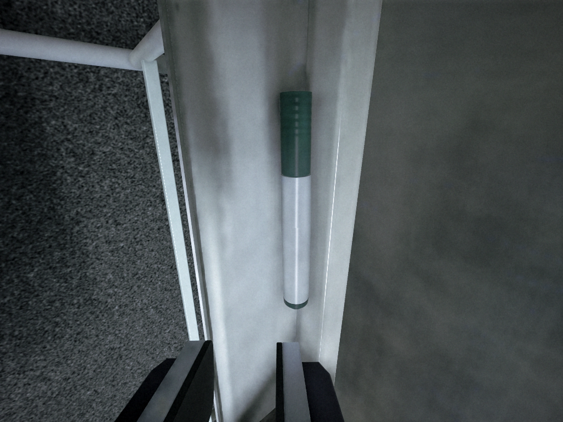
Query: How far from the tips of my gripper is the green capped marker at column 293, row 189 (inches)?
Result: 3.5 inches
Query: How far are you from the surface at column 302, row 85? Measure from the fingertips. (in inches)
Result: 5.3 inches
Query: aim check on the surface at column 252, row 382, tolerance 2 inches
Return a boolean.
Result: False
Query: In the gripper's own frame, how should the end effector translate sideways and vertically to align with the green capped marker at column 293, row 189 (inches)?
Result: Right: 0.7 inches; up: 2.1 inches
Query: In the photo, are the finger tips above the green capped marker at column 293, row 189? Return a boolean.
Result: False
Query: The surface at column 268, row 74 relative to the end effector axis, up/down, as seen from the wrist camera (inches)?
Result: Up: 4.3 inches
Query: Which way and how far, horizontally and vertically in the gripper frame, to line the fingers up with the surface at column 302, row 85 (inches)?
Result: Right: 0.9 inches; up: 4.3 inches
